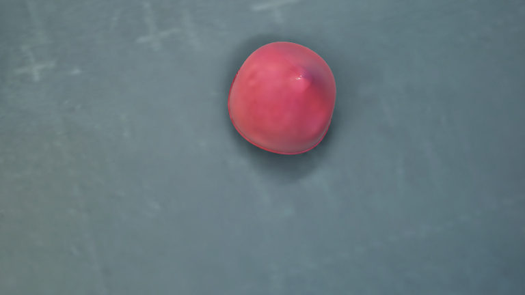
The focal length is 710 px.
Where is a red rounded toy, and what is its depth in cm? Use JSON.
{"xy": [286, 97], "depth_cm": 23.6}
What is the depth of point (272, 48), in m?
0.25
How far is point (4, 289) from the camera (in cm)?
27.3
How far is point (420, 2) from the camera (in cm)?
28.4
